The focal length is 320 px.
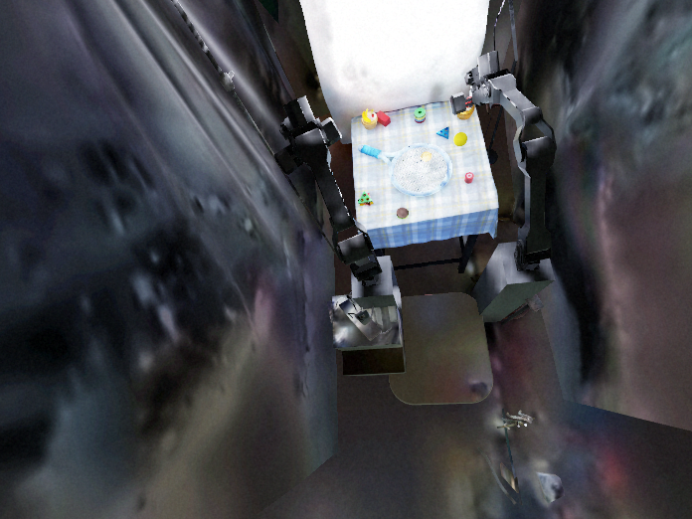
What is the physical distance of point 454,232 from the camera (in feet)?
4.01

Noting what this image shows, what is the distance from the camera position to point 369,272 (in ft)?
3.36

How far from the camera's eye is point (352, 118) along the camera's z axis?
1.36 meters

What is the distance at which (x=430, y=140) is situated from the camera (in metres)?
1.24

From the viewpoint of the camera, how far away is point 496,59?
3.041ft

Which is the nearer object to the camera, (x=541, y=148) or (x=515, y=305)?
(x=541, y=148)

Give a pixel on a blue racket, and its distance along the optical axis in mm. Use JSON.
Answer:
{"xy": [397, 154], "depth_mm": 1227}

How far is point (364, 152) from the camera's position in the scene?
1267mm

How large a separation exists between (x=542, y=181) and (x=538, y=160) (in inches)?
2.47

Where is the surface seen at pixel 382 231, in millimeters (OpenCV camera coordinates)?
(135, -104, 1182)

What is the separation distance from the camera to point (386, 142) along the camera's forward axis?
50.40 inches

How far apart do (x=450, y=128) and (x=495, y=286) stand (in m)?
0.62

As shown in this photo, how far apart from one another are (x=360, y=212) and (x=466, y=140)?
468 mm

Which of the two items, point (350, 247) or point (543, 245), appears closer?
point (350, 247)

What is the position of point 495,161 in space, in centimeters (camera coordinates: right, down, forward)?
(94.0, -61.5, 199.6)

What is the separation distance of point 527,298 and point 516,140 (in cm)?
65.6

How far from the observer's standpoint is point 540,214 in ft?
2.81

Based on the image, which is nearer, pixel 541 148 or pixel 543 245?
pixel 541 148
